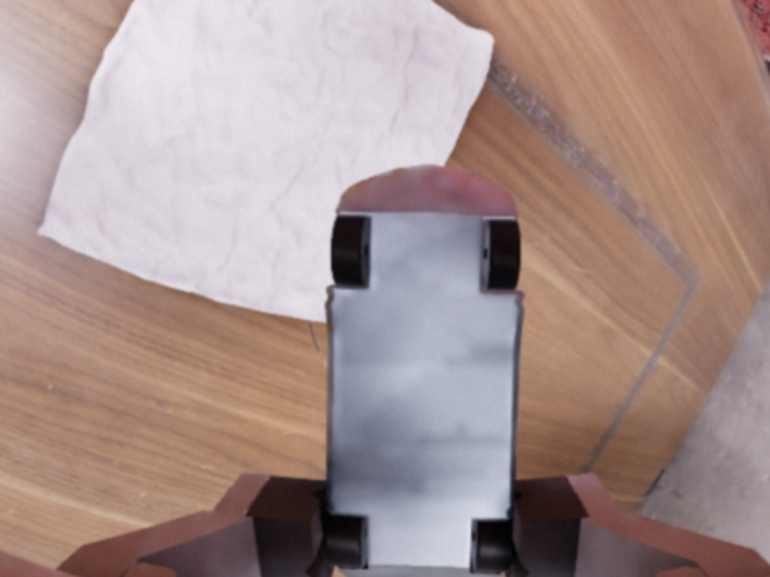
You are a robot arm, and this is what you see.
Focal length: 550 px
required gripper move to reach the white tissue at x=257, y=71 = left 0.08 metres; up 0.13 metres; forward 0.17 metres
